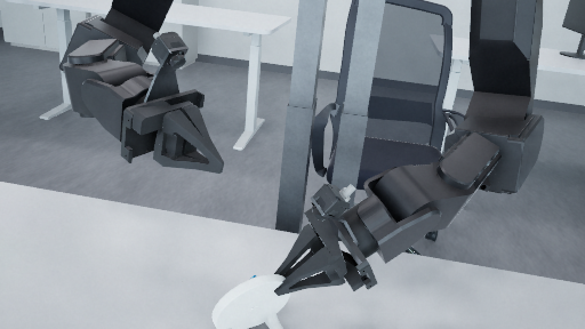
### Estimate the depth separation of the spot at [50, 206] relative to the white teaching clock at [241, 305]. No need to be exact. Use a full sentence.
From the viewpoint, the spot at [50, 206] is farther than the white teaching clock at [241, 305] by approximately 10 inches.

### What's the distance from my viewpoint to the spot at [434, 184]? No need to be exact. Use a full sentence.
The range from the camera to the spot at [434, 184] is 22 inches.

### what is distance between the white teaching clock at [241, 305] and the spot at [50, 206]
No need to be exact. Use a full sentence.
The Euclidean distance from the white teaching clock at [241, 305] to the spot at [50, 206] measures 17 inches.

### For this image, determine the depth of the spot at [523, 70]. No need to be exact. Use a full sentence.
From the viewpoint of this photo, the spot at [523, 70] is 28 inches away.

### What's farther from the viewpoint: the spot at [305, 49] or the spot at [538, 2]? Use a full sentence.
Between the spot at [538, 2] and the spot at [305, 49], the one that lies farther from the camera is the spot at [305, 49].

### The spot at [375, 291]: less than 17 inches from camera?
no

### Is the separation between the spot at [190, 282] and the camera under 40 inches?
yes

